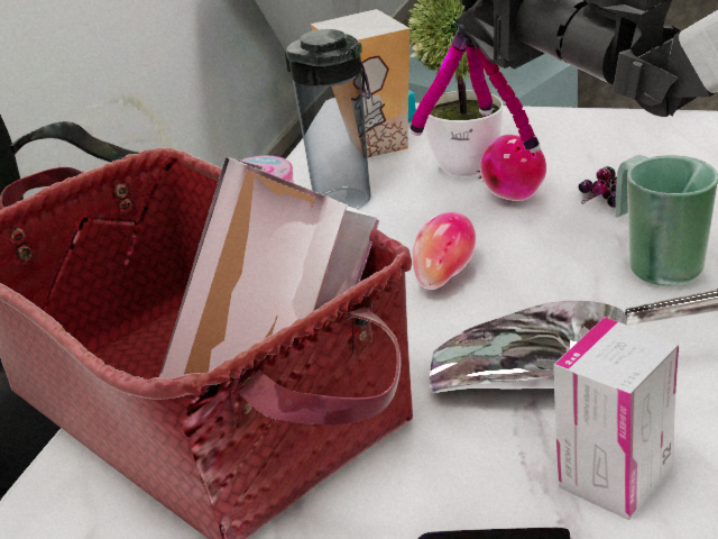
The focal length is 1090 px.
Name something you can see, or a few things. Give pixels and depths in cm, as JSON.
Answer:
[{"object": "clear grey water bottle", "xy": [316, 108], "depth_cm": 123.8}, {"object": "flexible tripod", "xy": [419, 119], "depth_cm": 114.6}, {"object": "silver metal scoop", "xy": [525, 355], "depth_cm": 101.9}, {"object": "green mug", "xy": [661, 212], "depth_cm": 106.1}]

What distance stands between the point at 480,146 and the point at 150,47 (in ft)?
4.32

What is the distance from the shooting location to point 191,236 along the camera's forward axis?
3.684ft

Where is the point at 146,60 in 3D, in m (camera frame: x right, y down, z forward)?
(-0.474, -0.467, 2.425)

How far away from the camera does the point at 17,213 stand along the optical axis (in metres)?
1.02

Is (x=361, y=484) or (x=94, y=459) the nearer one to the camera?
(x=361, y=484)

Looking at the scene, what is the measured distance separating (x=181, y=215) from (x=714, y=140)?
2.289 feet

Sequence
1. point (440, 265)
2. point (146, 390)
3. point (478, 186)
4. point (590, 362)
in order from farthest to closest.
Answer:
point (478, 186)
point (440, 265)
point (590, 362)
point (146, 390)

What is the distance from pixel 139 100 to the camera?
7.922 feet

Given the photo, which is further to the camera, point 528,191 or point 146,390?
point 528,191

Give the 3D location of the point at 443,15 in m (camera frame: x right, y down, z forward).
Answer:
(0.098, -0.294, 1.259)

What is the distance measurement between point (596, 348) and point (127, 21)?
1.76m

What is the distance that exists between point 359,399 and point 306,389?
0.10m

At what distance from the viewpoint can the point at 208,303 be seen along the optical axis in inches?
38.28

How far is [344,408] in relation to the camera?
75.8cm

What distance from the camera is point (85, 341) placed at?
3.621 feet

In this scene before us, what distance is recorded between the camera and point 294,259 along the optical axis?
908mm

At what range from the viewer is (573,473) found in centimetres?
85.9
